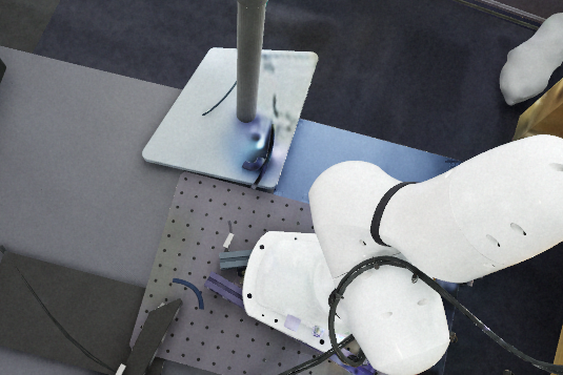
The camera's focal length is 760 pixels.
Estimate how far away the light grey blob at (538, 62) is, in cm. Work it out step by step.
Real span ≈ 12.1 cm
Opposite edges: (515, 47), (552, 71)
Apparent span = √((552 − 515)² + (71 − 47)²) = 44 px
Depth = focal length × real span ÷ apparent span = 760 × 12.1 ÷ 44 = 209.0 cm
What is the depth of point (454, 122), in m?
2.149
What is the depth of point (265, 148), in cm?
131.3
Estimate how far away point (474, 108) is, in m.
2.165
